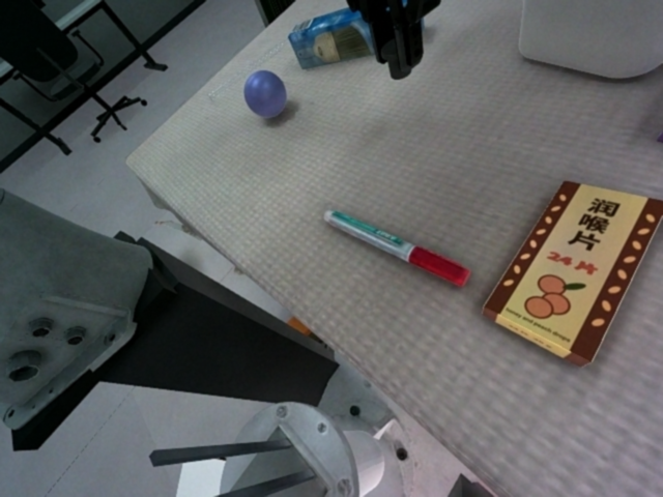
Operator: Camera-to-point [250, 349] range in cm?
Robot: The camera is 50.3 cm from point [250, 349].
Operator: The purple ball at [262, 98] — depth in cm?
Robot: Depth: 41.5 cm.
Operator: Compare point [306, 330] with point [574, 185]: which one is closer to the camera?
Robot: That's point [574, 185].
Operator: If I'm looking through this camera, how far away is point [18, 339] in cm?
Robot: Estimated at 26.7 cm.
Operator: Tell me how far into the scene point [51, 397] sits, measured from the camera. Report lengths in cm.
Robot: Its depth is about 29.6 cm.
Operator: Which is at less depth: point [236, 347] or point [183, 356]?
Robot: Point [183, 356], it seems.
